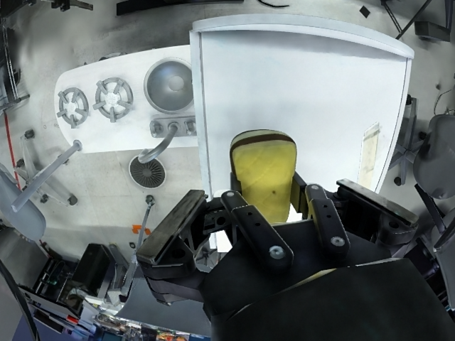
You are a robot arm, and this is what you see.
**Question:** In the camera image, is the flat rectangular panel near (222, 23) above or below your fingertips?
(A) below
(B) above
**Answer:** (B) above

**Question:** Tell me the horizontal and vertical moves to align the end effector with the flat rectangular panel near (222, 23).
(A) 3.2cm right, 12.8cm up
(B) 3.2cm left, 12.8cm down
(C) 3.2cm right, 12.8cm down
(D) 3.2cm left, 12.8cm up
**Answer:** (D) 3.2cm left, 12.8cm up

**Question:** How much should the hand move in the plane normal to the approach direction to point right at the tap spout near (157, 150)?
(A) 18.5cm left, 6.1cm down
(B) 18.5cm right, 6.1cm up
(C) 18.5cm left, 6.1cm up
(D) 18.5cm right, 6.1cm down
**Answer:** (A) 18.5cm left, 6.1cm down

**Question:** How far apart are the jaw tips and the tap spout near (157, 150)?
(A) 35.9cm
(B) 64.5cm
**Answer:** (A) 35.9cm

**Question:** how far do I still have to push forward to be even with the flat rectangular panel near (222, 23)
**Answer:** 1.5cm

